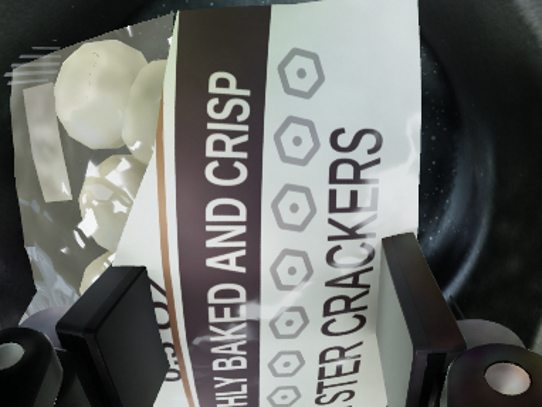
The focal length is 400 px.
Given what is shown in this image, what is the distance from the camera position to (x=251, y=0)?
134 millimetres

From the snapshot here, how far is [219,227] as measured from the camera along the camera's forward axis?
6.2cm

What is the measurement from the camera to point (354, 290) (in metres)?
0.07

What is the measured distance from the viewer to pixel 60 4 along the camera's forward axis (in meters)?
0.09

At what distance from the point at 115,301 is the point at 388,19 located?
59 mm

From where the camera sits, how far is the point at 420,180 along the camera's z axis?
5.93 inches

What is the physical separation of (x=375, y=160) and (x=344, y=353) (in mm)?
39

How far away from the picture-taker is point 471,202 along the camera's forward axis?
132 mm

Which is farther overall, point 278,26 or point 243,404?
point 243,404

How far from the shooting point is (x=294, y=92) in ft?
0.20

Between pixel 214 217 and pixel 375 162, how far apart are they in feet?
0.09

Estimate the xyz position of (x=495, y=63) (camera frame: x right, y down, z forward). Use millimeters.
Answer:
(56, -35, 86)

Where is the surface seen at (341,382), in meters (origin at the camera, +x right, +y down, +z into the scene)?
(0.014, 0.038, 0.079)

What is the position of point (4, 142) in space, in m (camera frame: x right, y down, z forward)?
(-0.085, -0.018, 0.108)

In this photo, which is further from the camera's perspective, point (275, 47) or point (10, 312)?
point (10, 312)

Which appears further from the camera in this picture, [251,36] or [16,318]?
[16,318]

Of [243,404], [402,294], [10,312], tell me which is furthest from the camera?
[10,312]

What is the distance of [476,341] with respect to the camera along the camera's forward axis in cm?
4.4

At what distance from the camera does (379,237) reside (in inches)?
2.69

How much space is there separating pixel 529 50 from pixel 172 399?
0.10 metres

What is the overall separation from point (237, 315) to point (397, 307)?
27mm

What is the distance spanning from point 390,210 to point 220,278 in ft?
0.10

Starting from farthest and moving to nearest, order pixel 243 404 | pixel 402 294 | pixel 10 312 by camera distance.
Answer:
pixel 10 312 > pixel 243 404 > pixel 402 294
